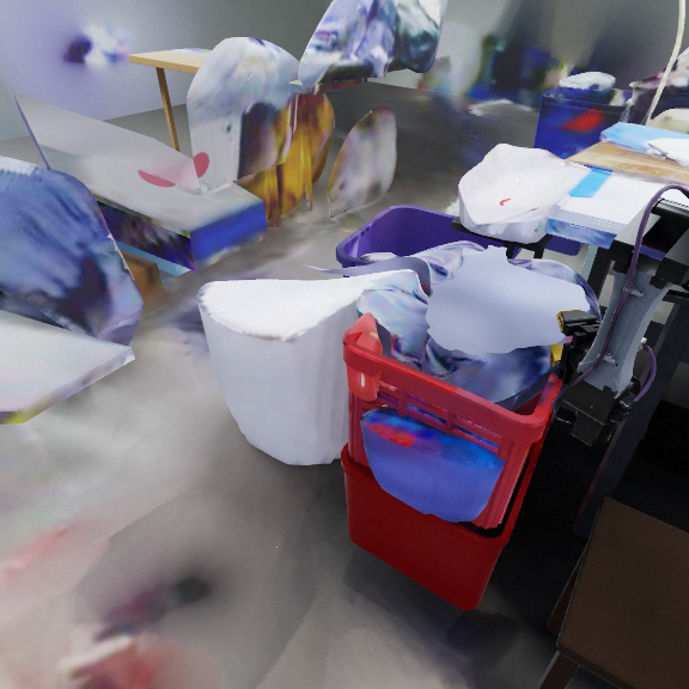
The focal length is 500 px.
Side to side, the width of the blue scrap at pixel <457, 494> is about 25 cm.
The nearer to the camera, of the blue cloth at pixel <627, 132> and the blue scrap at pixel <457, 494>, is the blue scrap.
